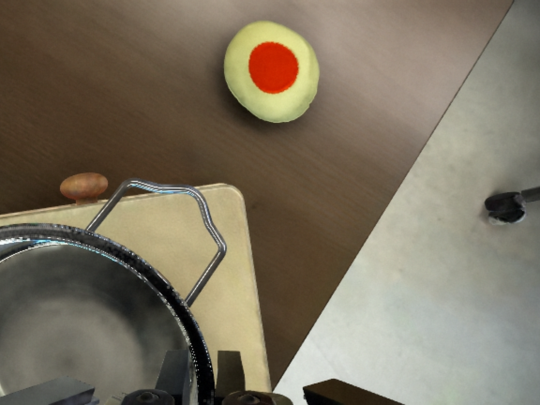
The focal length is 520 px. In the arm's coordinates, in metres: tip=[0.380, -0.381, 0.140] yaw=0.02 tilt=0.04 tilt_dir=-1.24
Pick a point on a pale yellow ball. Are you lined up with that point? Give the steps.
Pale yellow ball: pixel (277, 84)
Where the gripper would land: (206, 333)
Error right in the image ≈ 0.037 m
Error up in the image ≈ 0.109 m
Image right, in the arm's axes = (cos(yaw), sin(yaw)) = (cos(0.02), sin(0.02)) = (1.000, 0.020)
Image up, in the arm's axes = (-sin(yaw), cos(yaw)) = (-0.020, 1.000)
Move = error right · image right + error up · image up = 0.037 · (1.000, 0.020) + 0.109 · (-0.020, 1.000) = (0.035, 0.110) m
New position = tip + move = (0.380, -0.381) + (0.035, 0.110) = (0.415, -0.271) m
Length of the move = √(0.035² + 0.110²) = 0.115 m
Lined up (within 0.02 m)? 0.115 ≥ 0.02, so no
